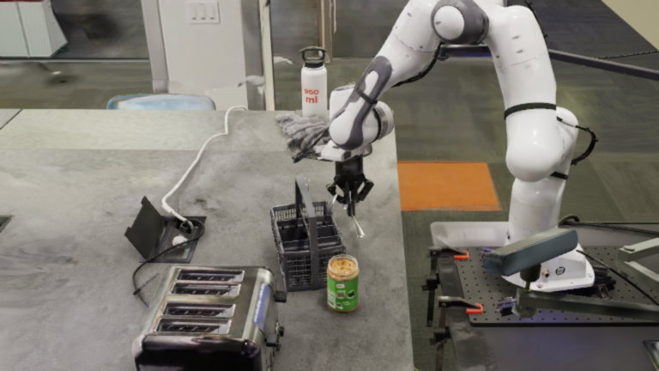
[INFO] the white bottle at [311, 81] distance from viewpoint: 8.2 feet
[INFO] how much farther the white cable at [165, 207] is than the peanut butter jar at [344, 278]: 1.4 feet
[INFO] proximity winner the spot at [573, 137] vs the black power cable at [183, 228]: the spot at [573, 137]
[INFO] the spot at [600, 320] range from camera: 5.2 feet
